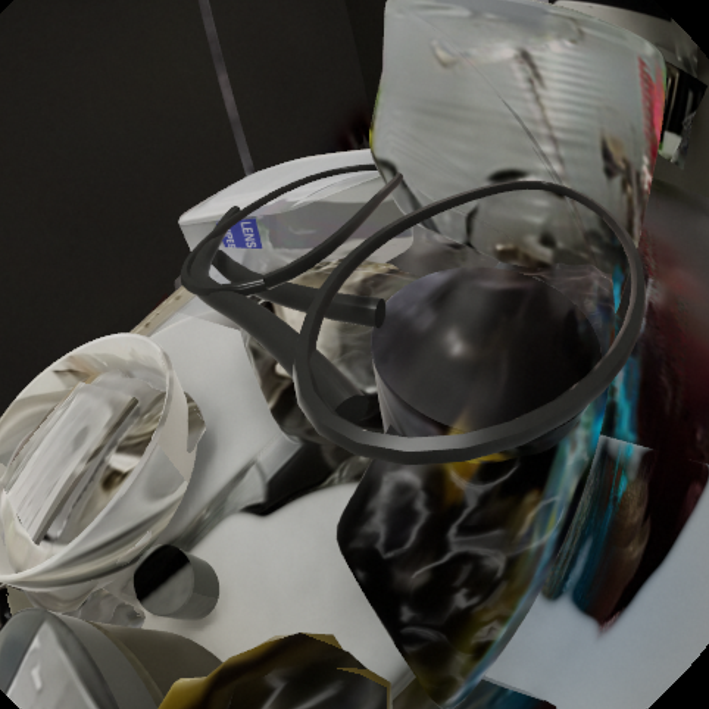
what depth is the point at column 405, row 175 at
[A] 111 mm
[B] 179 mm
A
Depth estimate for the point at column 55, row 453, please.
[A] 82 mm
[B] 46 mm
A
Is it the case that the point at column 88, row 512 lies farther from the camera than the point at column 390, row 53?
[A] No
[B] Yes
A
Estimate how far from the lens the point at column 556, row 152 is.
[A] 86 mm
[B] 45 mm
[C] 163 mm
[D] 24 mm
A
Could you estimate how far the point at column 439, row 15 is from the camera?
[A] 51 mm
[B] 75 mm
B
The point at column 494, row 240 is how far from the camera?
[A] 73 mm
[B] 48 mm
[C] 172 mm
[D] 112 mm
D
